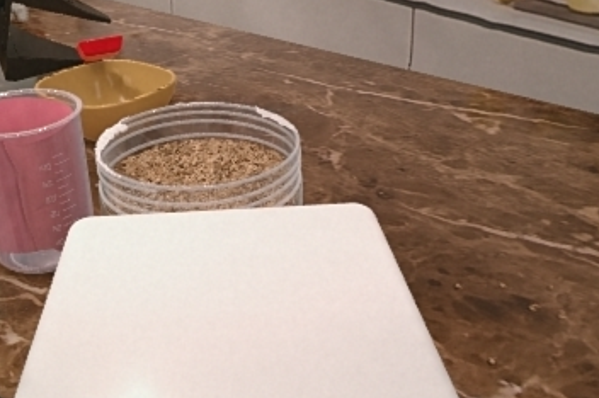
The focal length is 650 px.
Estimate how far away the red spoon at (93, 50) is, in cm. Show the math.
Physical size: about 3.1 cm
Opposite edges: (78, 53), (122, 46)
Apparent size = sqrt((122 - 78)^2 + (53 - 46)^2) = 45 px
Distance from the camera = focal length * physical size / apparent size = 650 * 3.1 / 45 = 44.8 cm
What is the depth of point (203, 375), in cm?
8.5
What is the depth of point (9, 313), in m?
0.309
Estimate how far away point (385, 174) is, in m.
0.422
